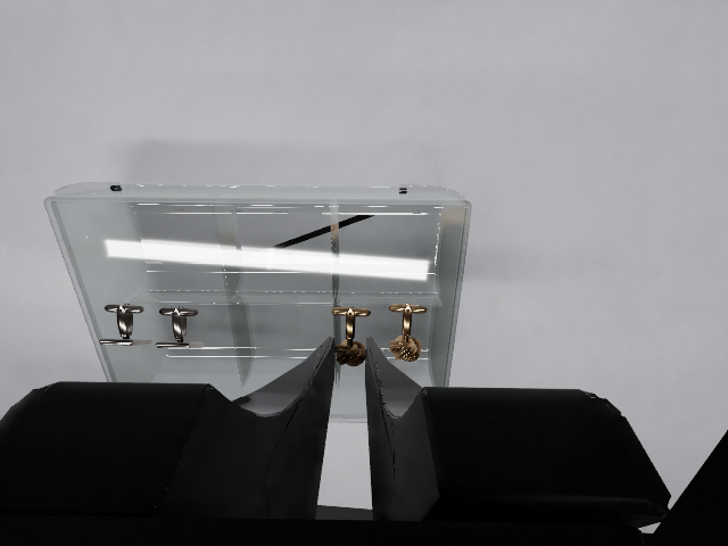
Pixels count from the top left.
Which is at less depth: the spot at pixel (645,170) or the silver cufflink at (180,327)?
[A] the spot at pixel (645,170)
[B] the silver cufflink at (180,327)
B
What depth does the camera see the spot at pixel (273,58) at?
[A] 6 inches
[B] 4 inches
A
From where this photo was taken, how far away is the bronze cufflink at (342,352)?
[A] 6 inches
[B] 8 inches
A
Check whether the spot at pixel (444,536) lies at a greater depth than the spot at pixel (549,298).
[A] No
[B] Yes
A
Would the spot at pixel (54,380) be farther from the viewpoint than the spot at pixel (157,46)?
[A] No
[B] Yes
B
